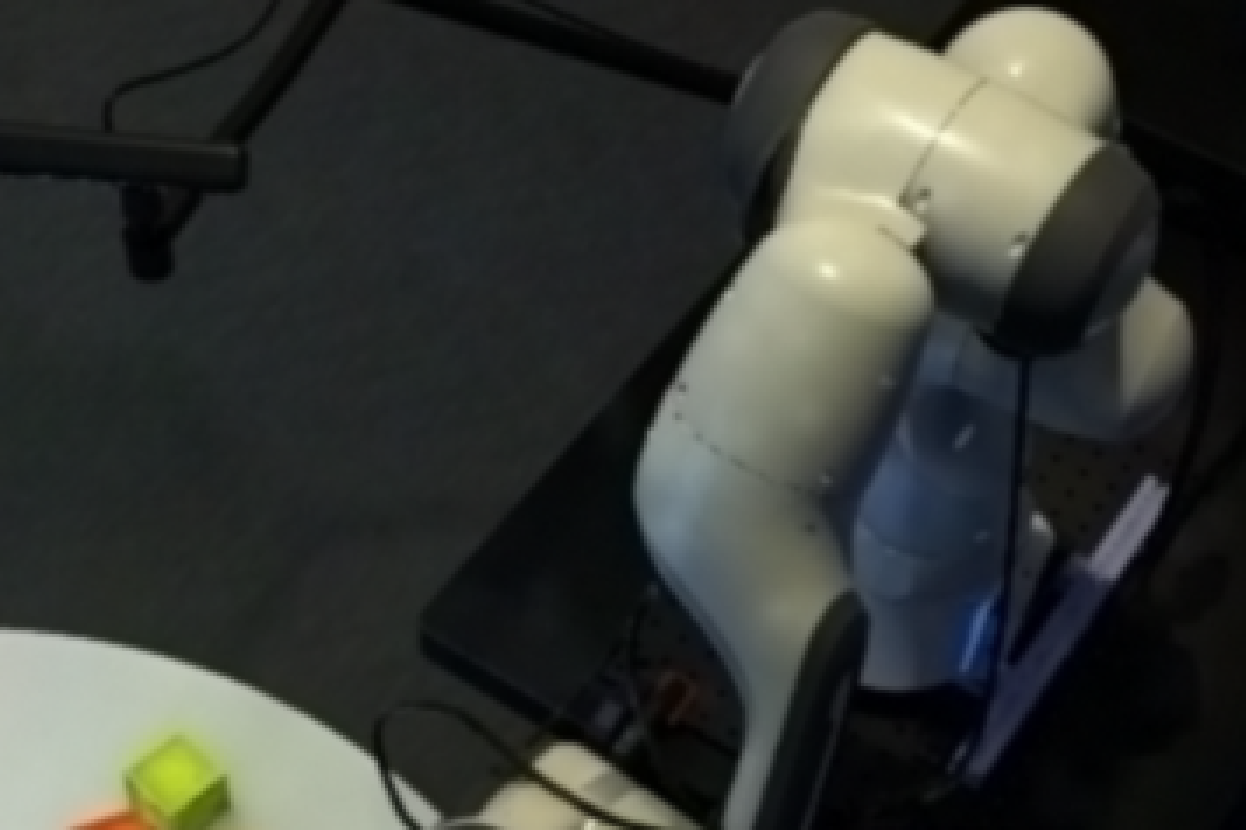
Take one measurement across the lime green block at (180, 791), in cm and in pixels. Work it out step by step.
True size ≈ 7.2 cm
Endpoints: (149, 749), (206, 825)
Apparent size = √((206 − 149)² + (825 − 749)²) = 95 px
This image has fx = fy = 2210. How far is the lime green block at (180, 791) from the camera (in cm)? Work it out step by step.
Distance from the camera = focal length × true size ÷ apparent size = 2210 × 7.2 ÷ 95 = 167.5 cm
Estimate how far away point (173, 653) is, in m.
2.61
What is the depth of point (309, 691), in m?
2.59
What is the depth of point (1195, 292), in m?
1.93
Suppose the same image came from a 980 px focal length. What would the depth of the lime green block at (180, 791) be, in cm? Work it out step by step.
Distance from the camera = focal length × true size ÷ apparent size = 980 × 7.2 ÷ 95 = 74.3 cm
